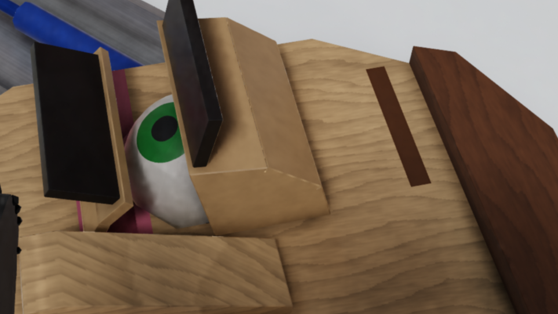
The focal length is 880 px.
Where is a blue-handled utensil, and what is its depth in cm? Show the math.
Location: (53, 26)
Edges: (19, 31), (34, 3)
Size in the image = sqrt((34 - 19)**2 + (31 - 3)**2) = 32 px
Physical size ~ 1.2 cm
Distance = focal length * physical size / size in the image = 880 * 1.2 / 32 = 33.0 cm
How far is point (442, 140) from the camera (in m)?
0.256
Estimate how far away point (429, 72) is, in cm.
26.1
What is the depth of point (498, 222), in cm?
23.1
